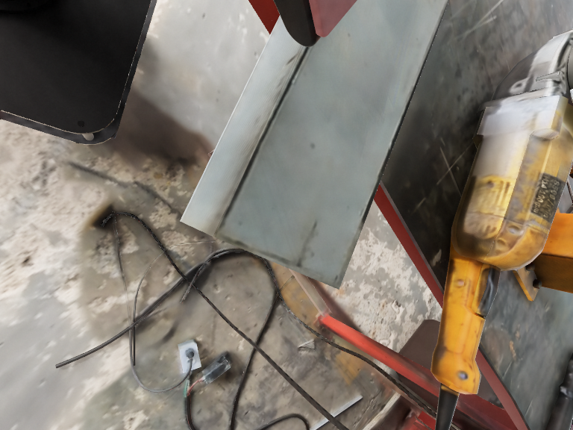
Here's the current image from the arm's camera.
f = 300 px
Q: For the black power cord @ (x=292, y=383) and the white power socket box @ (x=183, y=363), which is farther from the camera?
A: The white power socket box
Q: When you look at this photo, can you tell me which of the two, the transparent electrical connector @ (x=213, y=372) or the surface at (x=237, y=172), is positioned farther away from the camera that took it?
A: The transparent electrical connector @ (x=213, y=372)
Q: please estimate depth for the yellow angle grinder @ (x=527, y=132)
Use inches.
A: Around 14.0 inches
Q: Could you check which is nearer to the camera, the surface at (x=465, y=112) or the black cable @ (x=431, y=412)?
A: The surface at (x=465, y=112)
